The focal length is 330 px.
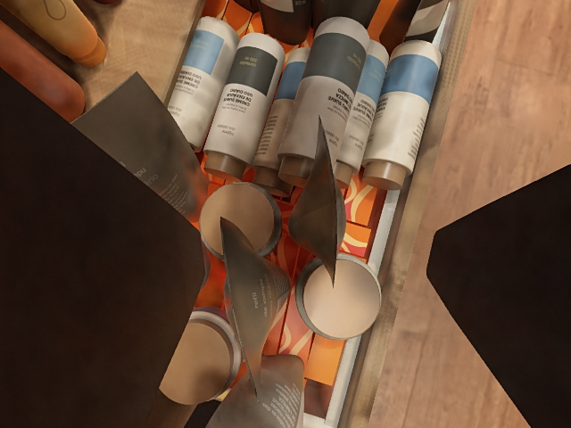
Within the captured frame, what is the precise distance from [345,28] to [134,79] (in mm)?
212

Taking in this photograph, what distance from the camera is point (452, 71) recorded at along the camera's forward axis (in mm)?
389

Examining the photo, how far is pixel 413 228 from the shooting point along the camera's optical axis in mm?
367

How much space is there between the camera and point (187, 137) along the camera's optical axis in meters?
0.37

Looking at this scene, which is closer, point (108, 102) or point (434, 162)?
point (108, 102)

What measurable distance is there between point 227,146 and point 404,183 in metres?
0.21

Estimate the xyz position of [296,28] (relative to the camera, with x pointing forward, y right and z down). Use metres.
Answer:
(0.404, 0.014, -0.225)

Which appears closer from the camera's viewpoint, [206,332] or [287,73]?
[206,332]

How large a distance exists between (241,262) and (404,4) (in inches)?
12.60

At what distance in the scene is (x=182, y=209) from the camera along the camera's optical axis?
33.6cm

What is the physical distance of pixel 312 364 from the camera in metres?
0.38

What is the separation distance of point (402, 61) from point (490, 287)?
15.06 inches

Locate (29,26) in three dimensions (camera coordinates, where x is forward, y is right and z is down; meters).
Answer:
(0.292, -0.224, -0.165)

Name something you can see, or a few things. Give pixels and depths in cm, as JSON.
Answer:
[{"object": "grey pouch", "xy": [320, 206], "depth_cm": 23.5}, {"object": "blue band bottle", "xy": [404, 108], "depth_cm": 36.1}, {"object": "dark gray band bottle", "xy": [328, 60], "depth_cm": 31.6}]

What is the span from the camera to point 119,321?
40 millimetres

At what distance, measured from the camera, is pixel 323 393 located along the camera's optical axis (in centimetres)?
42.5

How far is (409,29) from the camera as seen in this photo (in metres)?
0.36
